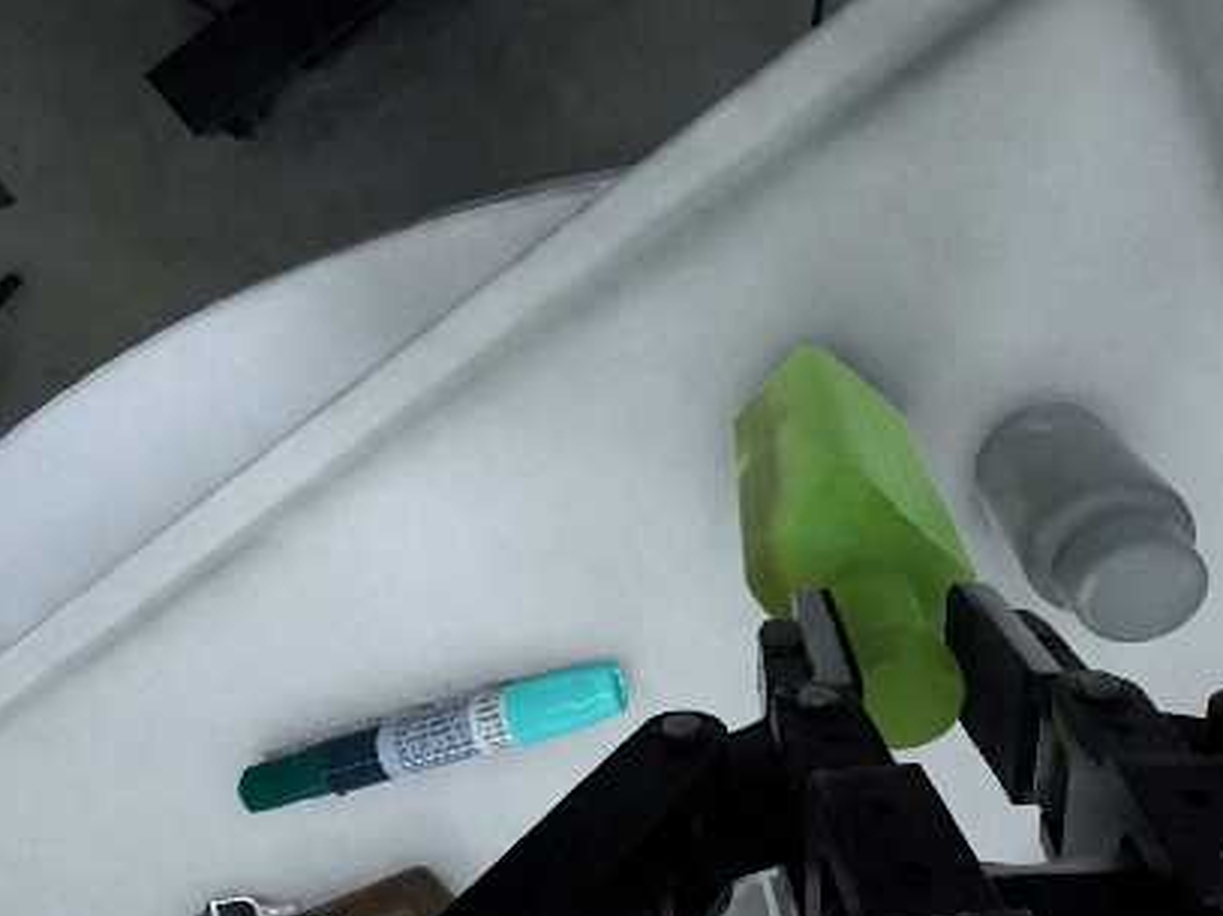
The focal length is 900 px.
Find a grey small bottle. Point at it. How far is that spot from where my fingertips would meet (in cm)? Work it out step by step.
Where the fingertips would meet: at (886, 638), depth ≈ 16.6 cm
Grey small bottle: at (1077, 530), depth ≈ 22.2 cm
Forward = object depth - fingertip depth = 22.2 - 16.6 = 5.6 cm
Right of the fingertips ≈ 5.7 cm
Down from the fingertips ≈ -1.8 cm
Straight-line distance = sqrt(forward^2 + right^2 + down^2) = sqrt(5.6^2 + 5.7^2 + (-1.8)^2) = 8.2 cm
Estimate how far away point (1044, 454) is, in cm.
24.3
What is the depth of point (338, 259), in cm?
24.7
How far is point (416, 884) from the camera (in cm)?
33.9
